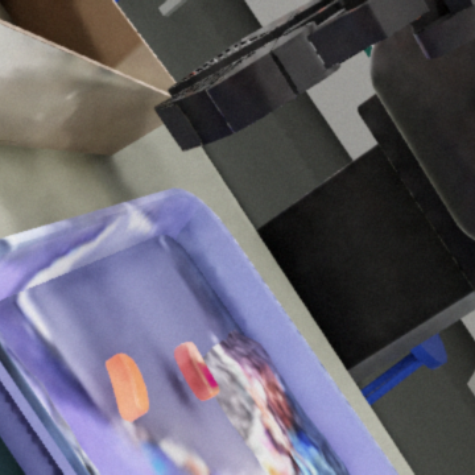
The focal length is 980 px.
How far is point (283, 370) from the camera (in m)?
0.65
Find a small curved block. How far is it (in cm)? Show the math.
Pixel: (195, 378)
Opposite edges: (180, 344), (211, 398)
Apparent size = √((211 − 180)² + (398 − 344)²) = 62 px
Physical size ≈ 3.3 cm
Depth = focal length × physical size ÷ apparent size = 980 × 3.3 ÷ 62 = 52.2 cm
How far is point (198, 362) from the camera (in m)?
0.53
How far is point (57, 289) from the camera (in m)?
0.49
